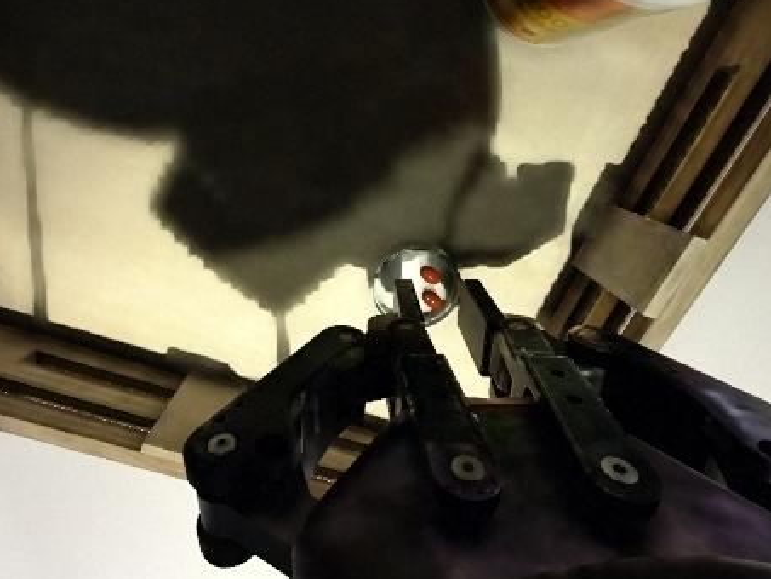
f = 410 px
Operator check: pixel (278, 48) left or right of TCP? Left.
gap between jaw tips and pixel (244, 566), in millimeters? Roughly 226 mm.
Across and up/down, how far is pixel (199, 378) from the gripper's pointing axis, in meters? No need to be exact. Left: 0.11 m / down: 0.05 m.
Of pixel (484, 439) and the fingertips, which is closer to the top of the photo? The fingertips.
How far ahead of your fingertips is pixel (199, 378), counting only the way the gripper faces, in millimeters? Roughly 16 mm.
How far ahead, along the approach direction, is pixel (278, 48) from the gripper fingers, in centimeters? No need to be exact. Roughly 2 cm.
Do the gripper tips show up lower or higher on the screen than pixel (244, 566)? Higher.
